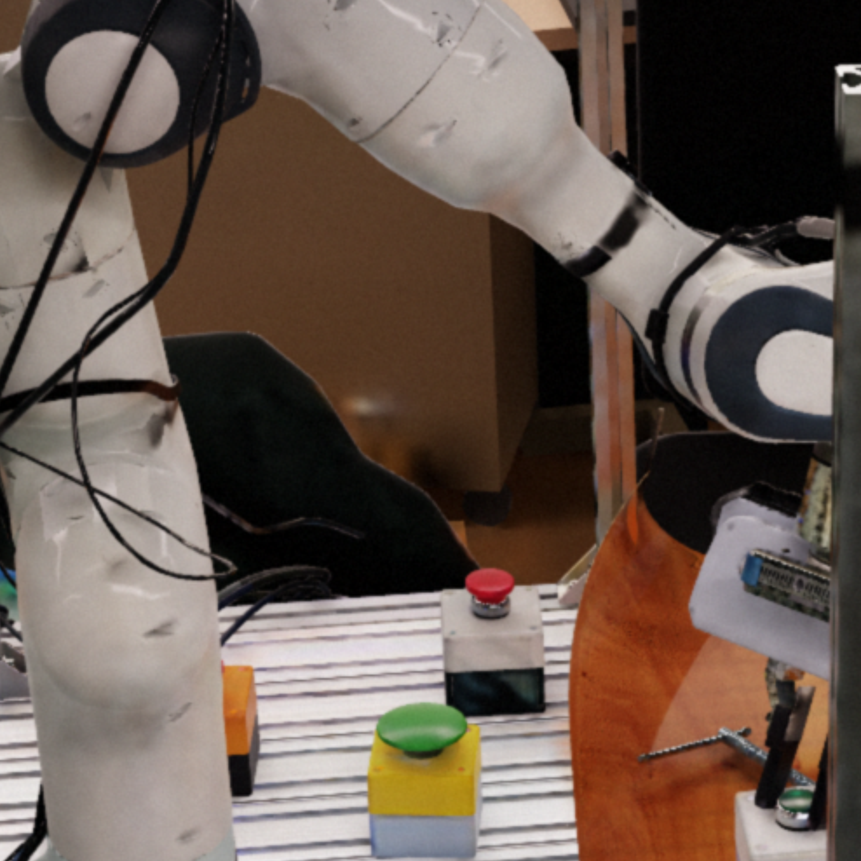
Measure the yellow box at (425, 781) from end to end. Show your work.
Physical size ≈ 10.5 cm
Edge pixels: (425, 702), (425, 857)
Size in the image = 857 - 702 = 155 px
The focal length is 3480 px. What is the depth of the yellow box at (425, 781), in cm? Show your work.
Depth = focal length · physical size / size in the image = 3480 · 10.5 / 155 = 235.7 cm
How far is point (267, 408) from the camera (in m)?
3.22
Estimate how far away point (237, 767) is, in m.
2.42
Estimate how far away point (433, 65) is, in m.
1.83
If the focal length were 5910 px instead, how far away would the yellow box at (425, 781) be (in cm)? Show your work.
Depth = focal length · physical size / size in the image = 5910 · 10.5 / 155 = 400.4 cm
